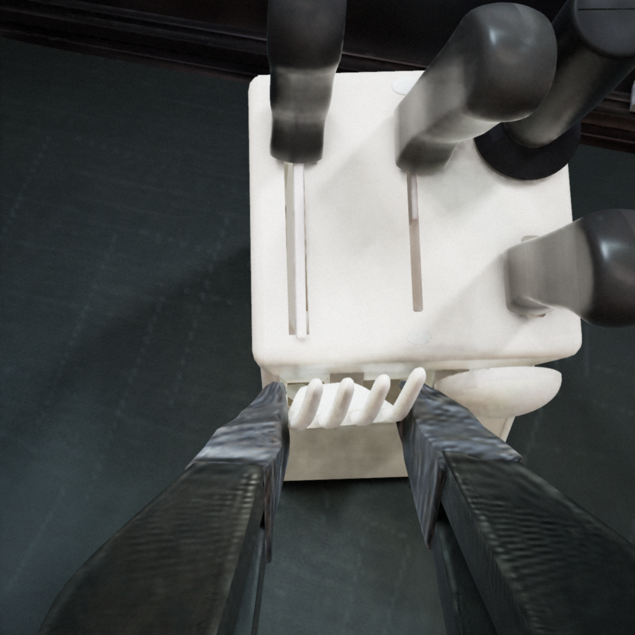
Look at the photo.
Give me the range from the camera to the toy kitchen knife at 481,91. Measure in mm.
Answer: 116 millimeters.
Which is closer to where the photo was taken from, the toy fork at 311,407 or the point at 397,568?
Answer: The toy fork at 311,407.
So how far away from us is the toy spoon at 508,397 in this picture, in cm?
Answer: 16.2 centimeters.
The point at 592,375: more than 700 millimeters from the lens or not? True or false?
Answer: False.
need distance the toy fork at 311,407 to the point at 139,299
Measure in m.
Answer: 0.191 meters.
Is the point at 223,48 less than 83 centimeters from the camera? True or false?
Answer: True.
